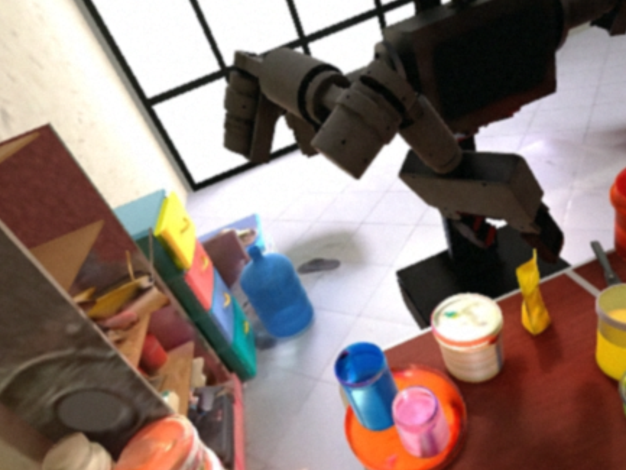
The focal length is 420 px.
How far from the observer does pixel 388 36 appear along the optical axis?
0.977 m

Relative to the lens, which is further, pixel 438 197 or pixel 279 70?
pixel 438 197

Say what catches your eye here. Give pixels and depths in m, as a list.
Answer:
- yellow twisted strip (531, 300): 0.800 m
- yellow box (171, 219): 1.695 m
- blue paint jar (372, 402): 0.741 m

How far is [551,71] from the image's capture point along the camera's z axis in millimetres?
931

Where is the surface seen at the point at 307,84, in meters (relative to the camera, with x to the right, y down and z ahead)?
(-0.004, -0.176, 0.501)

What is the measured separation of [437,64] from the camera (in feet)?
2.874

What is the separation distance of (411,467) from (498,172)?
532mm

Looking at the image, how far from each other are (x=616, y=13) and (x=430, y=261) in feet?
3.064

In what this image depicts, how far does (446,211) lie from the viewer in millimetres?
682

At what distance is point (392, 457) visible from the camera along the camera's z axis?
73.7 cm

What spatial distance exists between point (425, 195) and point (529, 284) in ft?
1.082

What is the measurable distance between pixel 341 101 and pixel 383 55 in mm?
555

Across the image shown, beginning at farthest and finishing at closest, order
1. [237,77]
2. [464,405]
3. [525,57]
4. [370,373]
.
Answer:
[525,57]
[370,373]
[464,405]
[237,77]

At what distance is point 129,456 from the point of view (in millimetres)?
1224

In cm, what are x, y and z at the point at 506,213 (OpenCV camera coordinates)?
(27.2, -3.0, 56.6)

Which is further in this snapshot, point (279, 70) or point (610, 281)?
point (610, 281)

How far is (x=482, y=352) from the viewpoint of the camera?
0.750 meters

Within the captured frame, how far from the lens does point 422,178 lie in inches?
22.98
